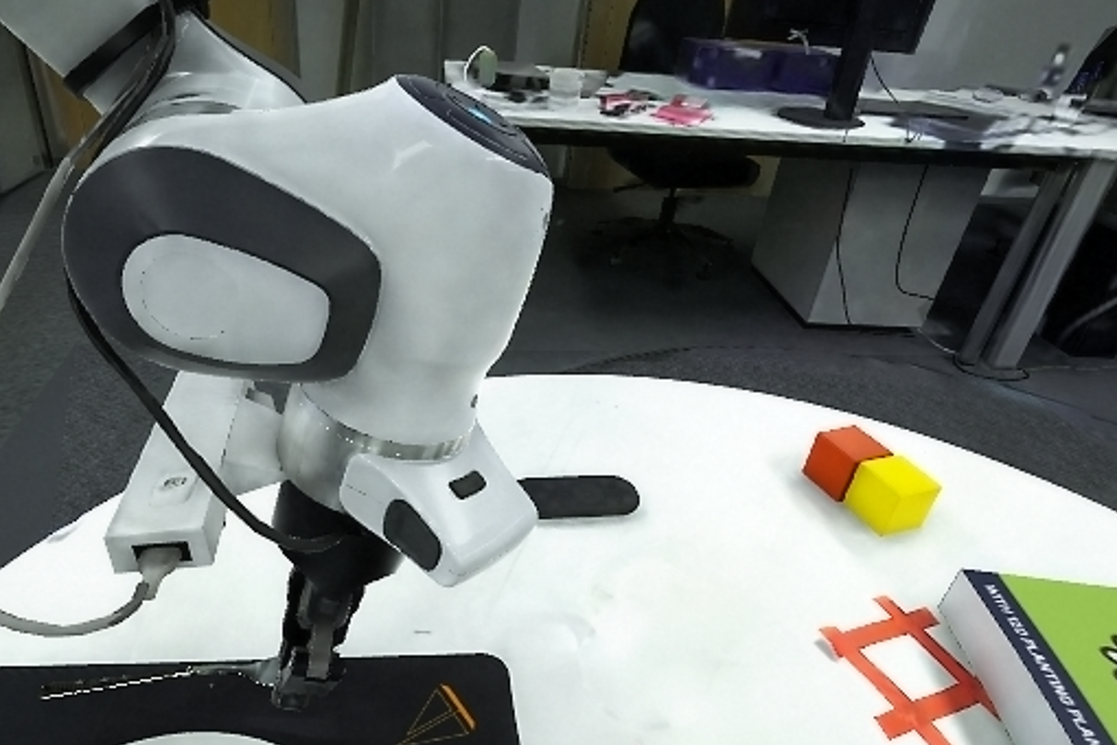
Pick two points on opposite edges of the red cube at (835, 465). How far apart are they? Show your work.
Real span ~ 6.8 cm
Edges: (818, 486), (864, 432)
Apparent span = sqrt((864 - 818)**2 + (486 - 432)**2) = 71 px
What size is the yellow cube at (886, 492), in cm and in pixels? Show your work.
Real span ~ 7.4 cm
Edges: (856, 470), (923, 520)
Apparent span = sqrt((923 - 856)**2 + (520 - 470)**2) = 84 px
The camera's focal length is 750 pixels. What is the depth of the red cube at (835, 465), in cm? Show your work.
Distance = focal length * real span / apparent span = 750 * 6.8 / 71 = 71.8 cm
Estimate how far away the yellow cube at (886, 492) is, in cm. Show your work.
Distance = focal length * real span / apparent span = 750 * 7.4 / 84 = 66.1 cm
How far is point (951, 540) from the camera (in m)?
0.682
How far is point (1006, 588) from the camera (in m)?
0.572
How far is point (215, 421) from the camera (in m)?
0.359
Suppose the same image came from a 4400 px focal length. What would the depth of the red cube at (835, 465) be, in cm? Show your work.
Distance = focal length * real span / apparent span = 4400 * 6.8 / 71 = 421.4 cm
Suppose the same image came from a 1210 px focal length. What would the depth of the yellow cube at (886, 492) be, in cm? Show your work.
Distance = focal length * real span / apparent span = 1210 * 7.4 / 84 = 106.6 cm
